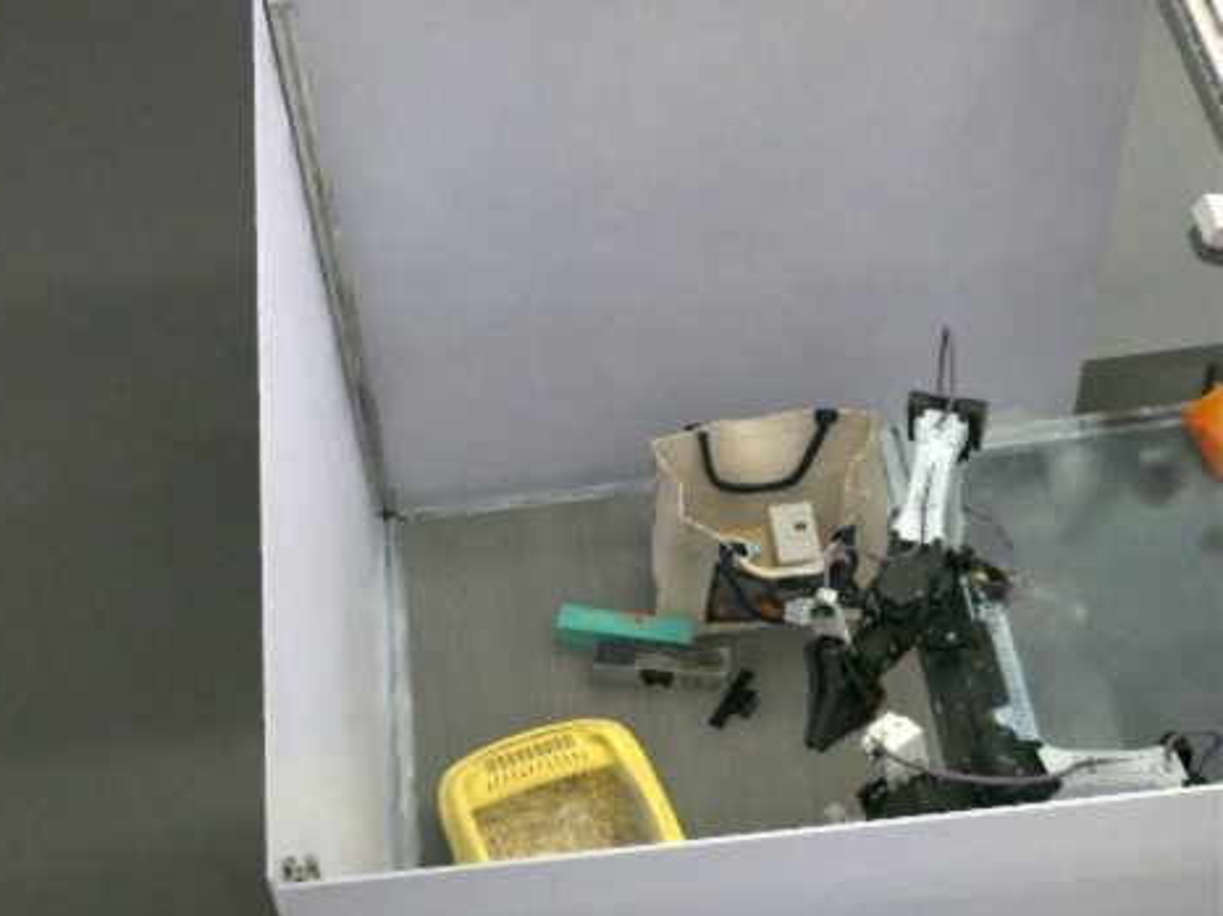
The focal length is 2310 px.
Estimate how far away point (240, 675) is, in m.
4.273
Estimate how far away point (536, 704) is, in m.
3.221
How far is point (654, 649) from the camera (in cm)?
319.6
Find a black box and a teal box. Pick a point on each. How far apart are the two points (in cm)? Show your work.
Black box: pixel (702, 662), depth ≈ 317.1 cm
Teal box: pixel (625, 628), depth ≈ 322.5 cm
Offset in the image plane ≈ 10.8 cm
Depth offset = 322.5 − 317.1 = 5.4 cm
Straight-line distance = √(offset in the image plane² + depth offset²) = √(10.8² + 5.4²) = 12.1 cm
